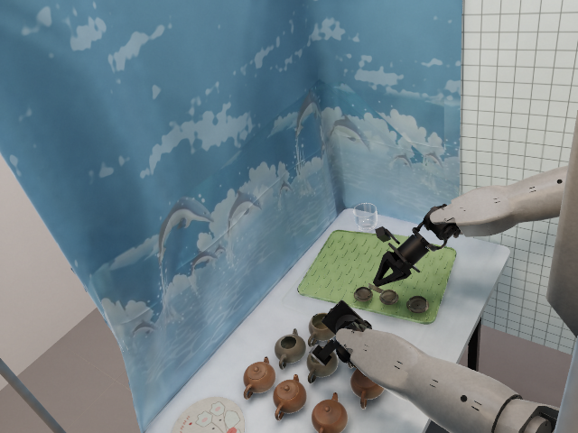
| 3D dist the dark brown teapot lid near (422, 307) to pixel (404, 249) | 19.7cm. |
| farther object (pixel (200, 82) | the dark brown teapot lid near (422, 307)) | The dark brown teapot lid near (422, 307). |
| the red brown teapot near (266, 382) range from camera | 117.5cm. |
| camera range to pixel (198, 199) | 115.1cm. |
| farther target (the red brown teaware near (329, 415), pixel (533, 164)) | Pixel (533, 164). |
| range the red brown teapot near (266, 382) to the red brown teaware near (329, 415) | 18.5cm. |
